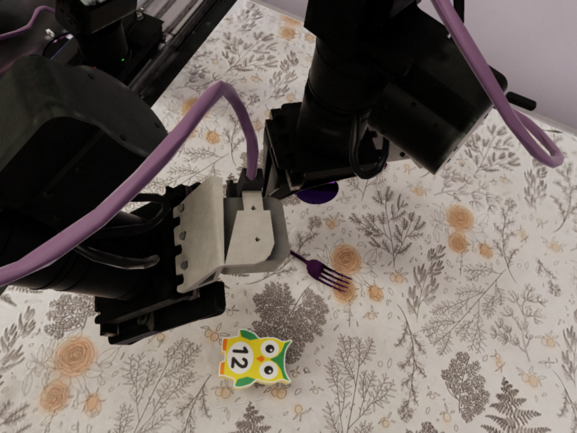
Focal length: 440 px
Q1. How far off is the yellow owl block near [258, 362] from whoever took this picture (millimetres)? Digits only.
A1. 427

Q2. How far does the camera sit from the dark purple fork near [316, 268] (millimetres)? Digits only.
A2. 550

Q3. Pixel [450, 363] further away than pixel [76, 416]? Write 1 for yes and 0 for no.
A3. 1

